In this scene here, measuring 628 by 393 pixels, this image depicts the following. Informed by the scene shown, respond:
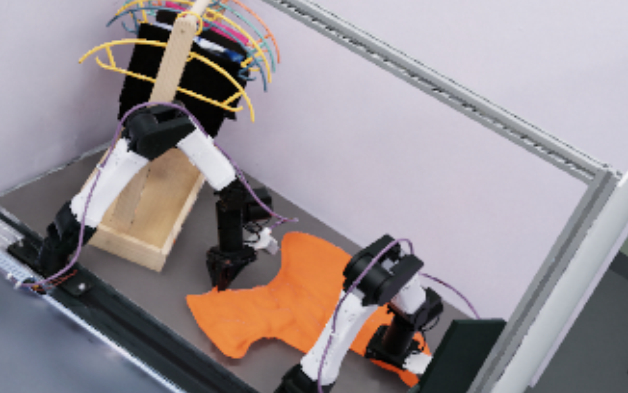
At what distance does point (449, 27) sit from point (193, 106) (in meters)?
0.617

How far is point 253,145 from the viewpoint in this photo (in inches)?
124.07

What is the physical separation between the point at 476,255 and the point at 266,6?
31.62 inches

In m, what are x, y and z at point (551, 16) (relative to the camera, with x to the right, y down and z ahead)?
(0.520, -0.395, 2.677)

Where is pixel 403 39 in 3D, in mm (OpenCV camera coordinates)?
(210, -370, 2853)

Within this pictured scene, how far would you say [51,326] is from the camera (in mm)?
2385

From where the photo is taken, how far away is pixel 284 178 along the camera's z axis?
3139 mm

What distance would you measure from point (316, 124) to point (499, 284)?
0.602 m

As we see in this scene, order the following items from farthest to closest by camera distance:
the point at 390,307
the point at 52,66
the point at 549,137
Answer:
the point at 52,66 → the point at 390,307 → the point at 549,137

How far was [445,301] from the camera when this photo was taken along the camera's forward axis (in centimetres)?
301.8

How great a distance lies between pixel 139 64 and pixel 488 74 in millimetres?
799

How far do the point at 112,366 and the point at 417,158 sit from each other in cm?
97.2

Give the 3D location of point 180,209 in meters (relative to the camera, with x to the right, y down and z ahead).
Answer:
(-0.326, 0.030, 2.901)

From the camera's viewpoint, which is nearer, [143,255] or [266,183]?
[143,255]

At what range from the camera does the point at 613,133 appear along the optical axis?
2697 mm

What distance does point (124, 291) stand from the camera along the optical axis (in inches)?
101.44

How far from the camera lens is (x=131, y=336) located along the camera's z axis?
8.046 feet

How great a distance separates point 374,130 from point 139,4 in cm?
64.8

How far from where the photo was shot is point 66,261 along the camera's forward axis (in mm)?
2514

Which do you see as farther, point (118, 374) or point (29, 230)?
point (29, 230)

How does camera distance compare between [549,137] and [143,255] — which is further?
[143,255]

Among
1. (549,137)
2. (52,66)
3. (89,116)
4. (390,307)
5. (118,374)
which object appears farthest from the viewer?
(89,116)

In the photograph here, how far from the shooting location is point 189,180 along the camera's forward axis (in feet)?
9.935
